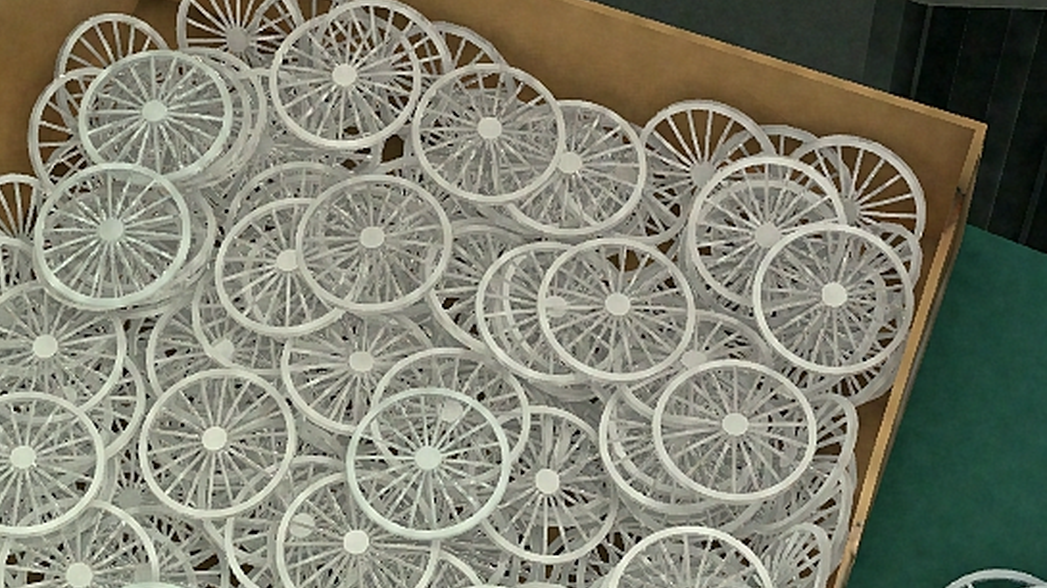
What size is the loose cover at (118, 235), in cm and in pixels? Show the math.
Actual size ≈ 5.2 cm
Edges: (35, 235), (192, 235)
Size in pixels = 192 − 35 = 157 px
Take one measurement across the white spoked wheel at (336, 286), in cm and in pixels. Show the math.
Actual size ≈ 8.4 cm
Edges: (224, 223), (437, 343)
Size in pixels = √((437 − 224)² + (343 − 223)²) = 244 px
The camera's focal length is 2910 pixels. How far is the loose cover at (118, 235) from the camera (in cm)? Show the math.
Distance = focal length × actual size ÷ size in pixels = 2910 × 5.2 ÷ 157 = 96.4 cm
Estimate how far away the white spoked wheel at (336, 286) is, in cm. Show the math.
Distance = focal length × actual size ÷ size in pixels = 2910 × 8.4 ÷ 244 = 100.2 cm
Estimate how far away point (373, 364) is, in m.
0.941
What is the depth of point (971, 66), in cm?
131.9
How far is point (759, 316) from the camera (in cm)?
93.4
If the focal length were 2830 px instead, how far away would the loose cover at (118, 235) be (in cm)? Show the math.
Distance = focal length × actual size ÷ size in pixels = 2830 × 5.2 ÷ 157 = 93.7 cm
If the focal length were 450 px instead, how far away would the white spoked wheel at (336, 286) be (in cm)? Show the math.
Distance = focal length × actual size ÷ size in pixels = 450 × 8.4 ÷ 244 = 15.5 cm
